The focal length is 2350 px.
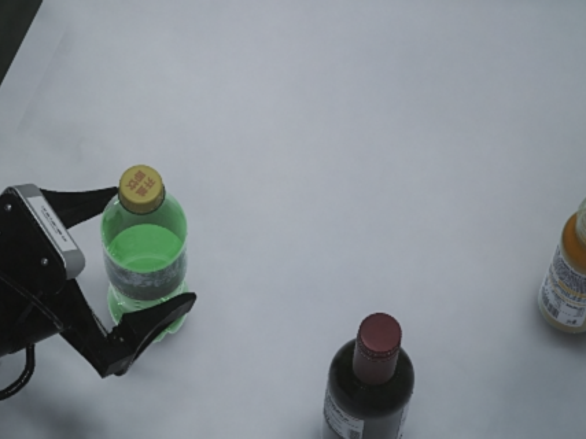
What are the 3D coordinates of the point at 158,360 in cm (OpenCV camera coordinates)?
(-10.3, 10.8, 181.1)

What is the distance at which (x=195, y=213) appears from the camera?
1859 millimetres

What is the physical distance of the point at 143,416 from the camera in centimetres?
179.4

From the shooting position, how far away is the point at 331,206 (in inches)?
73.44

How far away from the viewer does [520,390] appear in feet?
5.94

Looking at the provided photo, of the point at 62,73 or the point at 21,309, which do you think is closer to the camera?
the point at 21,309

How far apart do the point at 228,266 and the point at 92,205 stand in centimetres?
16.6

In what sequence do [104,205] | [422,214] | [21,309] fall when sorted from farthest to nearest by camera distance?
[422,214] → [104,205] → [21,309]

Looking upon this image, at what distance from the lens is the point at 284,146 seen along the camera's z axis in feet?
6.18

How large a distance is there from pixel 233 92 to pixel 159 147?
77mm

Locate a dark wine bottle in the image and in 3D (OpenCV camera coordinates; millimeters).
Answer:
(376, 399), at (58, 125, 1635)

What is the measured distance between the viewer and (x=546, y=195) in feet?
6.15

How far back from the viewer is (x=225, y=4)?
1.93 m

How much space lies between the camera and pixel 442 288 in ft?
6.04

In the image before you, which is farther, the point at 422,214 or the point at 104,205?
the point at 422,214

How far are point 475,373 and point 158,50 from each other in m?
0.37

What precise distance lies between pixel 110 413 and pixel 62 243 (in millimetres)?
240

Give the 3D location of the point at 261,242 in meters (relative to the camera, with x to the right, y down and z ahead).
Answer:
(-0.025, 0.018, 1.852)
